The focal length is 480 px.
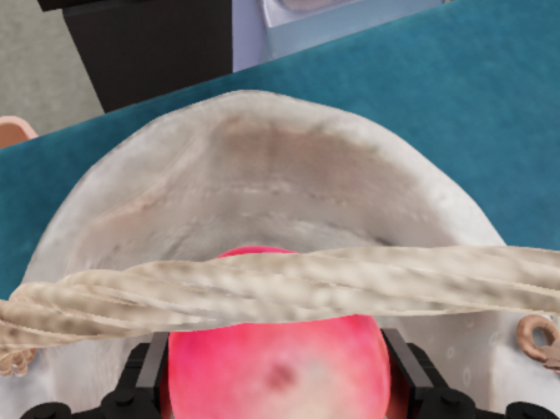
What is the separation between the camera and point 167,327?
81 mm

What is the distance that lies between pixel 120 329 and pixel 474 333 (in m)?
0.17

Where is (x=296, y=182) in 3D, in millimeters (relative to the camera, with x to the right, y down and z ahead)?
(8, -14, 259)

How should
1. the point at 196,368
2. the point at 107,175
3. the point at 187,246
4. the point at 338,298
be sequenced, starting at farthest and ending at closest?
1. the point at 187,246
2. the point at 107,175
3. the point at 196,368
4. the point at 338,298

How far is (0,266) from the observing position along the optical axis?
29.5 cm

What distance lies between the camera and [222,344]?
0.13m

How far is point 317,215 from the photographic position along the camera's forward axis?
27.8cm

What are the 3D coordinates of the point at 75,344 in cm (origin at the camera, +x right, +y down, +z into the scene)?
(-9.3, 6.2, 21.1)

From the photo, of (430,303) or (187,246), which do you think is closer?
(430,303)

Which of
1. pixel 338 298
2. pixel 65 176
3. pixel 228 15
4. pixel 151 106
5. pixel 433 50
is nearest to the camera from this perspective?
pixel 338 298

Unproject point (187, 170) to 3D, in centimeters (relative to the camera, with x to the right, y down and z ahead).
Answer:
(-4.4, -1.8, 22.5)

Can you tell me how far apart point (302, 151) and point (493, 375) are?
126 millimetres

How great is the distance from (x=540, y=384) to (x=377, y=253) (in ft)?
0.48

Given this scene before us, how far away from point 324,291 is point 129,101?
18.48 inches

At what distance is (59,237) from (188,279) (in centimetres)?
13.4

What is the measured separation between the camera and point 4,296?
11.31 inches

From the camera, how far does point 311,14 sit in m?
0.61

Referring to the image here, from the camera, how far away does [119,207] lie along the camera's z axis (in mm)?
202

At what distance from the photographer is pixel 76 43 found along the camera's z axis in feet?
1.34

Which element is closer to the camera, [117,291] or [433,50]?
[117,291]

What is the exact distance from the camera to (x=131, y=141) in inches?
8.37

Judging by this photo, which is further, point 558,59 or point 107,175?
point 558,59

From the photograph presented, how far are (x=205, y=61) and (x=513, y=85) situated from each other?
0.893 feet
